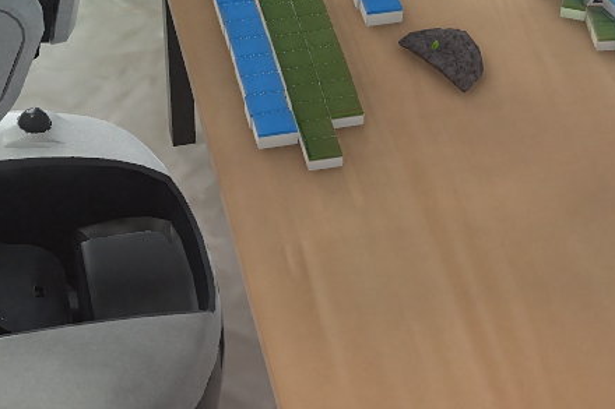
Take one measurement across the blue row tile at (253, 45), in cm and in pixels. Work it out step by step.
True size ~ 4.7 cm
Endpoints: (230, 53), (269, 40)
Apparent size = sqrt((269 - 230)**2 + (53 - 40)**2) = 41 px
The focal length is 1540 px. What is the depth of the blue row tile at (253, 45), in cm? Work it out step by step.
Depth = focal length * true size / apparent size = 1540 * 4.7 / 41 = 176.5 cm
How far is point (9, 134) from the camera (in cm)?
213.4
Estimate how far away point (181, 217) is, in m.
2.174
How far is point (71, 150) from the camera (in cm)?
214.4
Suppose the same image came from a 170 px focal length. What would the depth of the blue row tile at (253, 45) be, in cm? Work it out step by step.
Depth = focal length * true size / apparent size = 170 * 4.7 / 41 = 19.5 cm
